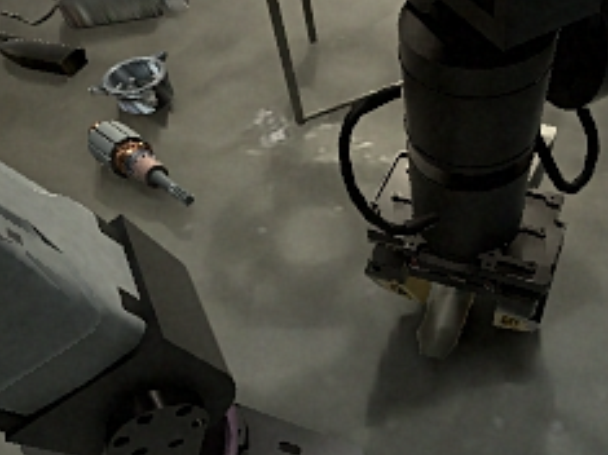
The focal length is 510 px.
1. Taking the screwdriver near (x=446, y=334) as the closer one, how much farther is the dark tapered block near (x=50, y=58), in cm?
32.1 centimetres behind.
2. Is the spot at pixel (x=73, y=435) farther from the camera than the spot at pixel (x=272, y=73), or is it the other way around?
Probably the spot at pixel (x=272, y=73).
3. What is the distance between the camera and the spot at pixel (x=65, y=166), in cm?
Estimated at 52.9 centimetres.
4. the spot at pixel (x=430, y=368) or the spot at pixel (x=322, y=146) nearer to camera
The spot at pixel (x=430, y=368), it seems.
